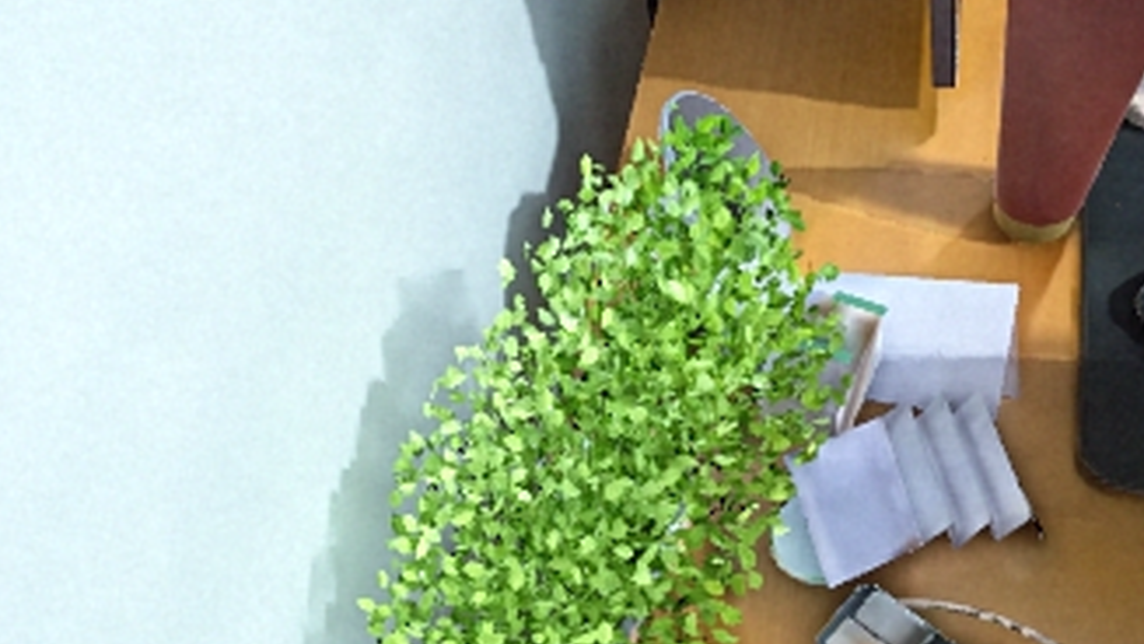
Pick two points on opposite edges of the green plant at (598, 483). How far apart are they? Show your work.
Real span ≈ 15.2 cm
Opposite edges: (438, 406), (754, 559)
Apparent span = √((754 - 438)² + (559 - 406)²) = 351 px
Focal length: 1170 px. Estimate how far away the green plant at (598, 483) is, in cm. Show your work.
Depth = focal length · real span / apparent span = 1170 · 15.2 / 351 = 50.7 cm
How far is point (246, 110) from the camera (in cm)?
46.6
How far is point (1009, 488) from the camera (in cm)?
57.8
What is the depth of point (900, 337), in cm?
64.8
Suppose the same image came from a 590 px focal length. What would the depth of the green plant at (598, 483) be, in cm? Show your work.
Depth = focal length · real span / apparent span = 590 · 15.2 / 351 = 25.5 cm
